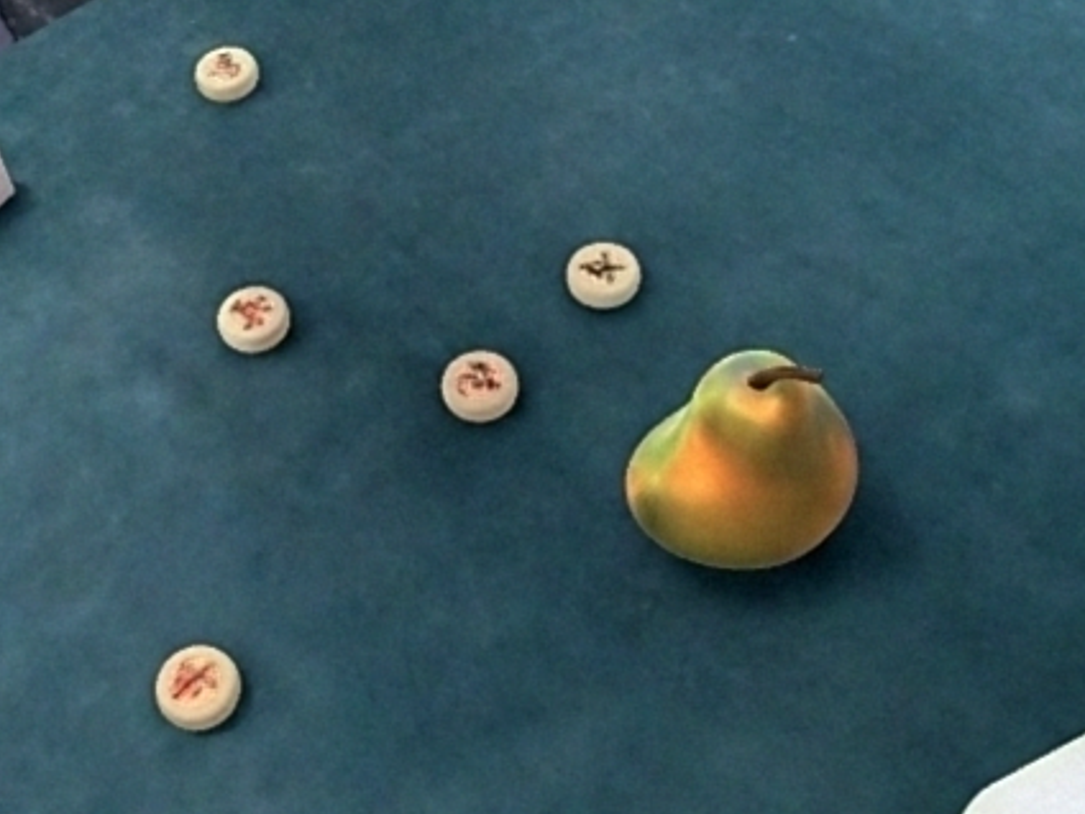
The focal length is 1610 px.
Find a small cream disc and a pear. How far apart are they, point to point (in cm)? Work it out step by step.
Small cream disc: pixel (213, 684), depth ≈ 50.6 cm
Pear: pixel (728, 467), depth ≈ 46.6 cm
Difference across the image ≈ 16.9 cm
Depth difference = 50.6 - 46.6 = 4.0 cm
Total distance = √(difference across the image² + depth difference²) = √(16.9² + 4.0²) = 17.4 cm
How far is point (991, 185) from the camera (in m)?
0.60
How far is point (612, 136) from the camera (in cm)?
64.1
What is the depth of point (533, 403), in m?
0.57
